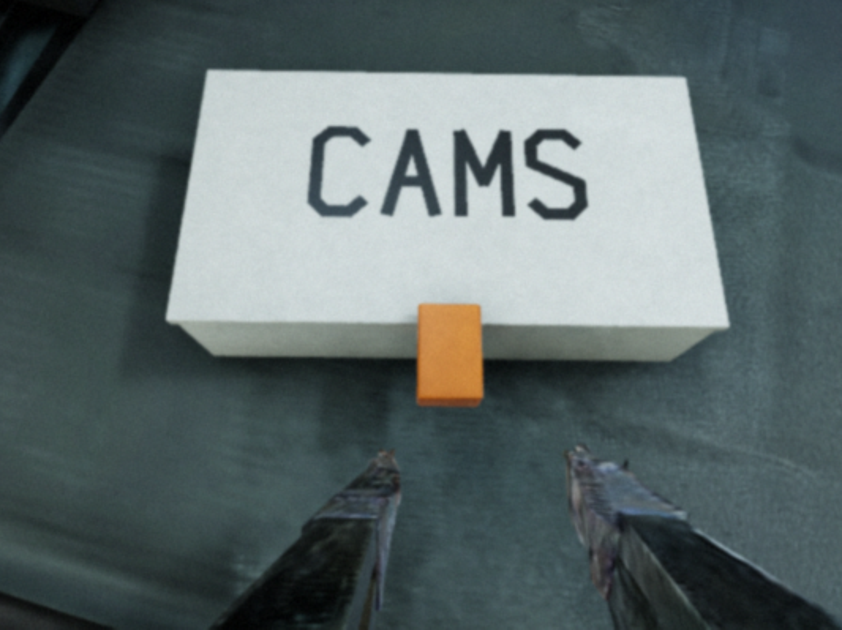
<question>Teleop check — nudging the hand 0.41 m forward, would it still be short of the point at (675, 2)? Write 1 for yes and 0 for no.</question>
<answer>0</answer>
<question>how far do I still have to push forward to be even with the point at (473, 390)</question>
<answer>23 mm</answer>
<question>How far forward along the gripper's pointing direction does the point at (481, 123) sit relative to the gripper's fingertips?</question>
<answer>102 mm</answer>
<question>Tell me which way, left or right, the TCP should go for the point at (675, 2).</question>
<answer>right</answer>
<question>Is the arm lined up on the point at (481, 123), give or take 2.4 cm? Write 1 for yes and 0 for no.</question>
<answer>0</answer>
